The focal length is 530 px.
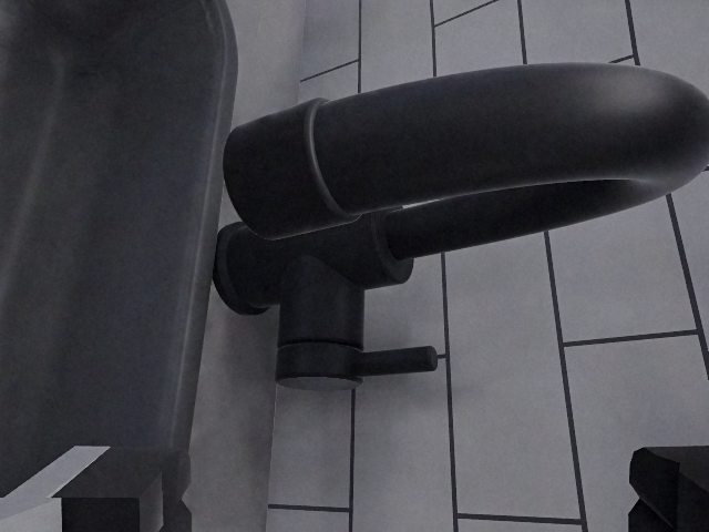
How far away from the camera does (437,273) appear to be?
0.194 m

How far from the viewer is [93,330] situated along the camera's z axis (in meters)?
0.181

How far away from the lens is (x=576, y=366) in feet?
0.523

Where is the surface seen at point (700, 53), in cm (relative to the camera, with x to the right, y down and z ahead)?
(11.4, -7.0, 17.3)

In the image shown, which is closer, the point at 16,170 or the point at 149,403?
the point at 149,403

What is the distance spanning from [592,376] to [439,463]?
2.16 inches

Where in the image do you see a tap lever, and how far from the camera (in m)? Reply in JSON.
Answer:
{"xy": [297, 369], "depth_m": 0.159}

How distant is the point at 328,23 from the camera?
0.275 metres

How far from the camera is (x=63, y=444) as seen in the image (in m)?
0.168

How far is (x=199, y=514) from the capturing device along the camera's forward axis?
167 mm

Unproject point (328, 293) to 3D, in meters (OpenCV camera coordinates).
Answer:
(-0.008, 0.009, 0.168)

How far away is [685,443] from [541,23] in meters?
0.159

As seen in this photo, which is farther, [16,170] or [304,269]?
[16,170]

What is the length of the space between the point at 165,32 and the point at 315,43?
0.274ft

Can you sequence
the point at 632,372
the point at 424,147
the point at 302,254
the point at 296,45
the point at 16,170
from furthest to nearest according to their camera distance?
the point at 296,45, the point at 16,170, the point at 302,254, the point at 632,372, the point at 424,147

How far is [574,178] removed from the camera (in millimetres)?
75

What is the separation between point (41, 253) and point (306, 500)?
0.439ft

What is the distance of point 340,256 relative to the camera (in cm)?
16.8
